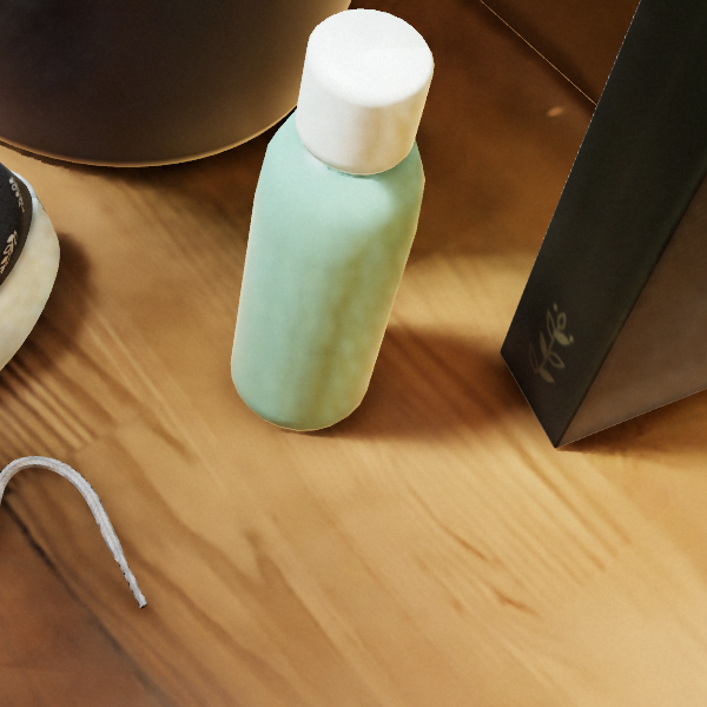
### Distance of the spot at 86,544 from the lens (m)?
roughly 0.431m

### Distance of the spot at 608,106 relative to the mint green flask at 367,171 (m)?
roughly 0.080m

### Camera-to-mint green flask at 367,171 range (m)?
roughly 0.363m

### Of the spot at 224,88 and the spot at 407,680, which sits deeper in the scene?
the spot at 224,88

### How far would I have to move to get from the spot at 238,66 to the spot at 224,88 in a straight line (m)?
roughly 0.013m

